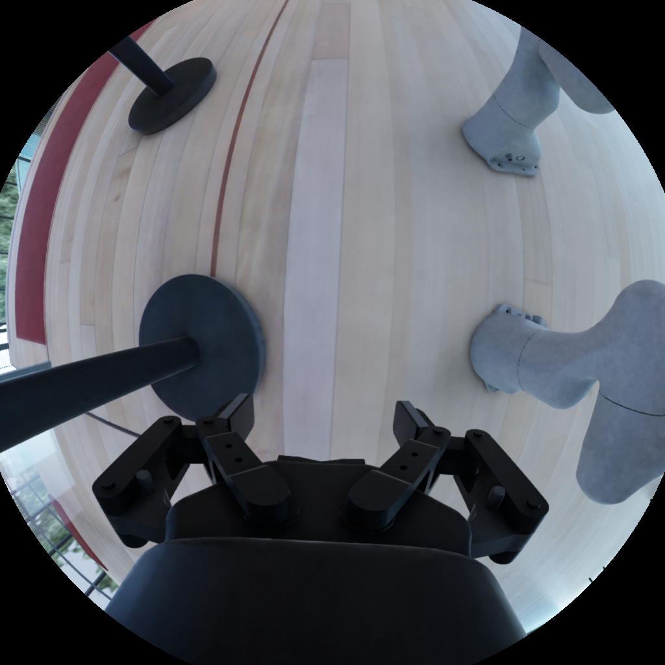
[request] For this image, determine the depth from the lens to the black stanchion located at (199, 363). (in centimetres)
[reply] approximately 43.6 centimeters
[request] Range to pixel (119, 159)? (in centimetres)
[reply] approximately 43.3 centimeters
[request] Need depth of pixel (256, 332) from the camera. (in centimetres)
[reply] approximately 43.0 centimeters
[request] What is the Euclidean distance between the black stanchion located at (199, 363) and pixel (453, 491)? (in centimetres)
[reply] approximately 67.1 centimeters
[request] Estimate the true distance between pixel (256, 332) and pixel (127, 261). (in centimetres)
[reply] approximately 43.4 centimeters
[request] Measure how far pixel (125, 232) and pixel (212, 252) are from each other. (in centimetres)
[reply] approximately 31.5 centimeters
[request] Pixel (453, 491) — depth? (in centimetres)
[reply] approximately 49.4 centimeters
